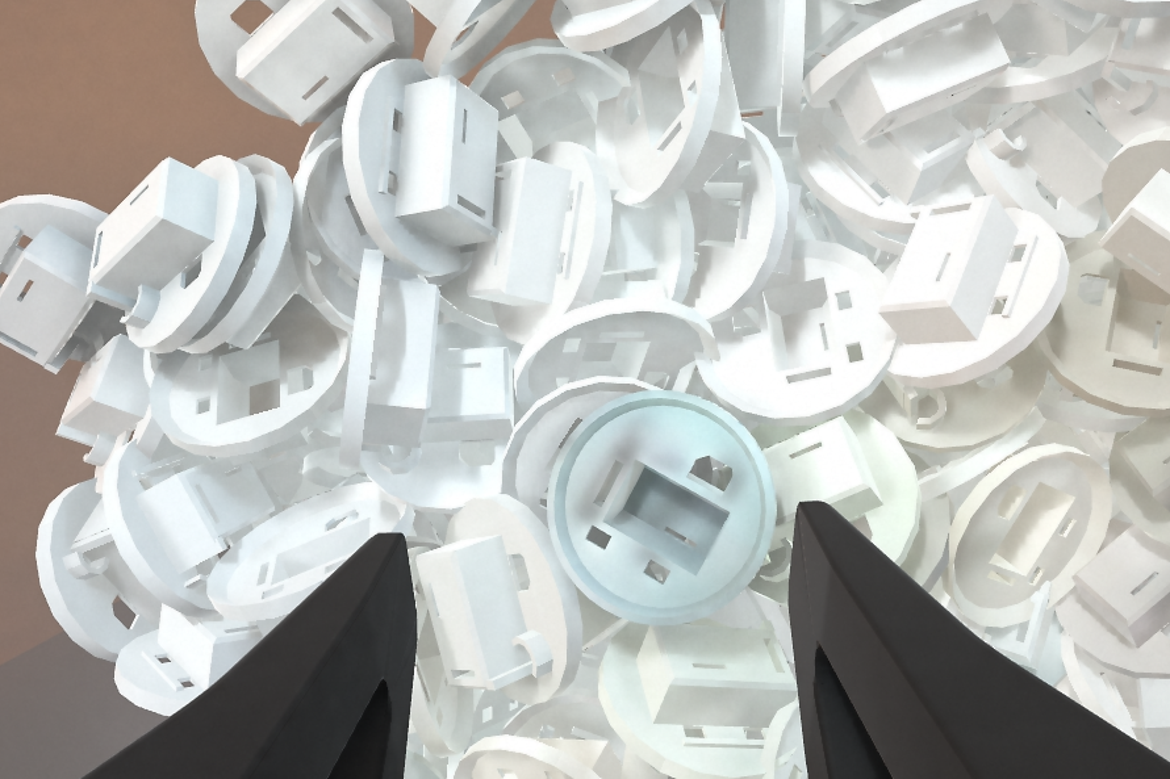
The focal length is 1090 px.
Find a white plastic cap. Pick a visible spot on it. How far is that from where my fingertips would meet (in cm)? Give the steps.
Where the fingertips would meet: at (602, 561), depth: about 11.5 cm
White plastic cap: at (638, 447), depth: about 15.8 cm
Ahead = object depth - fingertip depth = 15.8 - 11.5 = 4.3 cm
Right of the fingertips: about 0.3 cm
Down from the fingertips: about -0.9 cm
Distance = sqrt(ahead^2 + right^2 + down^2) = sqrt(4.3^2 + 0.3^2 + (-0.9)^2) = 4.4 cm
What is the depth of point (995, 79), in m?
0.168
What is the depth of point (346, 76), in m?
0.170
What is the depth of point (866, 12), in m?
0.170
